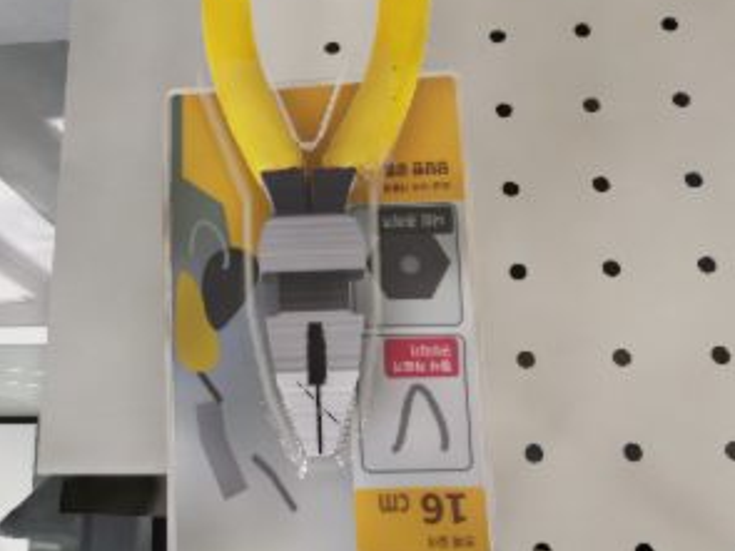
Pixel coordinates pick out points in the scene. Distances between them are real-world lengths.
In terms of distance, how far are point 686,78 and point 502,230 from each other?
83 mm

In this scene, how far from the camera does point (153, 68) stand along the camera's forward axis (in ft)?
0.96

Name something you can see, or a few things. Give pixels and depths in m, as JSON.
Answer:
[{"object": "yellow pliers", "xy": [320, 385], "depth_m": 0.143}]

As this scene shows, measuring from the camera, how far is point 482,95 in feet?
0.84

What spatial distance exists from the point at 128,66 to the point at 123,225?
72 millimetres

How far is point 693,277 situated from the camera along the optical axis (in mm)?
237

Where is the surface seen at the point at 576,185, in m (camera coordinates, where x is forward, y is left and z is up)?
(0.246, -0.068, 0.029)

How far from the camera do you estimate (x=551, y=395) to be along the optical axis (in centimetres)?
22.6

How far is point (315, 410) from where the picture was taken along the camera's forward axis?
0.465 feet

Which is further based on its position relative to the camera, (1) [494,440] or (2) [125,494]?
(2) [125,494]

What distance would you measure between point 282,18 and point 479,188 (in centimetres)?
9.7

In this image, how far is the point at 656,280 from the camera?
237mm

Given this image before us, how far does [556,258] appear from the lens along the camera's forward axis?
23.9 centimetres

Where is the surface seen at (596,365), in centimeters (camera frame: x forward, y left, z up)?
(22.9, -7.0, -2.9)

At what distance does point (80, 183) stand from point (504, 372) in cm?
18.1

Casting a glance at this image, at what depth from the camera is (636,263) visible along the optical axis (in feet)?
0.78
